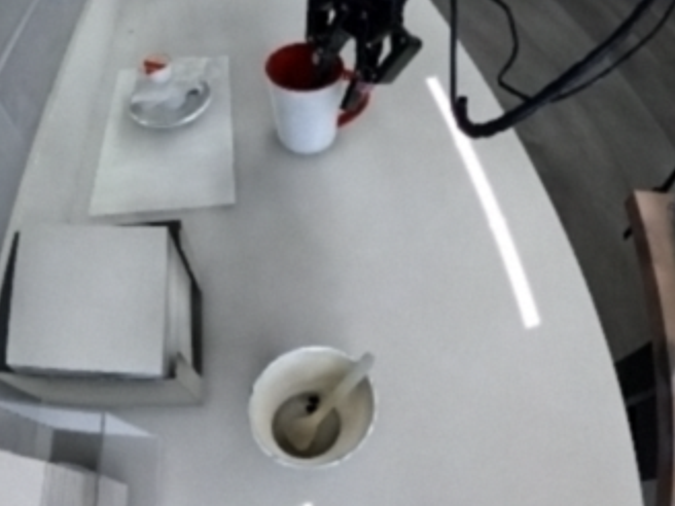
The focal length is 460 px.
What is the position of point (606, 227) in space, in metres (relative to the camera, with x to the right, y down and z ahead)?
(1.045, -0.042, 1.584)

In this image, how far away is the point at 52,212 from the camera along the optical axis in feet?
1.44

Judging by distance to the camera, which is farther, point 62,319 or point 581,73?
point 62,319

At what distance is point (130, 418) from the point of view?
1.270 feet

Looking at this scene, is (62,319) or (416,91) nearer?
(62,319)

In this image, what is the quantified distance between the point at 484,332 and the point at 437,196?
0.17 m

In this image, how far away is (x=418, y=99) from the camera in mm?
617

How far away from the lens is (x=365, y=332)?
1.485ft

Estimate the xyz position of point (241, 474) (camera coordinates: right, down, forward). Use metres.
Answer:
(-0.072, 0.201, 0.377)

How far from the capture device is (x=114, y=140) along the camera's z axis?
548 mm

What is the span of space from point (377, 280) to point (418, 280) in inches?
1.74

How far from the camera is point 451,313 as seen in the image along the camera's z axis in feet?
1.53

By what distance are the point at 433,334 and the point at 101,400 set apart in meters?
0.32

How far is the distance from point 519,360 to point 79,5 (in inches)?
29.57

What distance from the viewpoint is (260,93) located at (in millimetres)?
607

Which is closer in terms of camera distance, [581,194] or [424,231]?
[424,231]

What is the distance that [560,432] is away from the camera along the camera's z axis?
1.344ft
